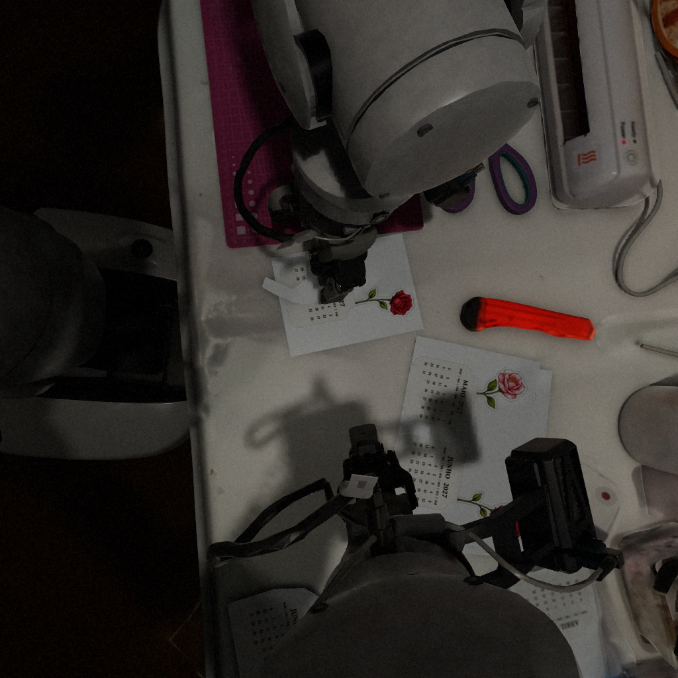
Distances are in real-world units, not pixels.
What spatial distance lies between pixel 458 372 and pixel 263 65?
1.356 feet

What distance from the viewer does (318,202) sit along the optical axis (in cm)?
24.9

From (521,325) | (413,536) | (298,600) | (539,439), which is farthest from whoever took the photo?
(521,325)

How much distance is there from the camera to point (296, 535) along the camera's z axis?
0.527 ft

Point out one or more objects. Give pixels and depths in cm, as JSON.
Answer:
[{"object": "purple scissors", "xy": [502, 196], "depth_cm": 49.0}, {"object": "cord", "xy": [620, 267], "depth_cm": 49.6}]

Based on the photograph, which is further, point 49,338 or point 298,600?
point 49,338

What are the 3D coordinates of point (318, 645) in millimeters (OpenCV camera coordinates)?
(-5, 77, 107)

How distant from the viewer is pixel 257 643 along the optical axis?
431mm

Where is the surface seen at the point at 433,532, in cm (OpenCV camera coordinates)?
(4.3, 8.8, 19.5)

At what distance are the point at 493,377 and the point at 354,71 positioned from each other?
0.391m

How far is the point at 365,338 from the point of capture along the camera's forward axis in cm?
47.3

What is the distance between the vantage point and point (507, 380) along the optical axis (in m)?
0.479

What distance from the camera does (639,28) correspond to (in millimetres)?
465

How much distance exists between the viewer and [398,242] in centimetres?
48.4

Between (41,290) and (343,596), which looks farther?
(41,290)

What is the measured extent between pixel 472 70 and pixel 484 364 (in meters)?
0.379

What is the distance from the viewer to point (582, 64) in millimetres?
464

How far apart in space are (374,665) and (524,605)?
0.043 m
